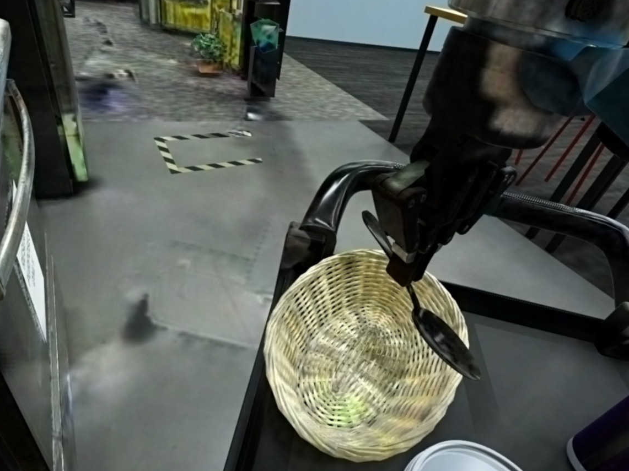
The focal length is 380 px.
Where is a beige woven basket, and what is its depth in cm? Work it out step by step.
Location: (383, 429)
Edge pixels: (298, 277), (407, 450)
Apparent size = √((407 - 298)² + (450 - 277)²) = 204 px
Actual size ≈ 16.7 cm
Distance from the camera = focal length · actual size / apparent size = 380 · 16.7 / 204 = 31.1 cm
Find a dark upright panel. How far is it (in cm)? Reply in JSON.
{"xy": [69, 107], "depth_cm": 161.7}
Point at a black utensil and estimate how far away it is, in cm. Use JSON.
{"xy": [436, 330], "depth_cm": 30.2}
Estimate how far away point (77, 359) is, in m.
1.217
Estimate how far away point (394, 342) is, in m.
0.396
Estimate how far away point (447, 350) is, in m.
0.292
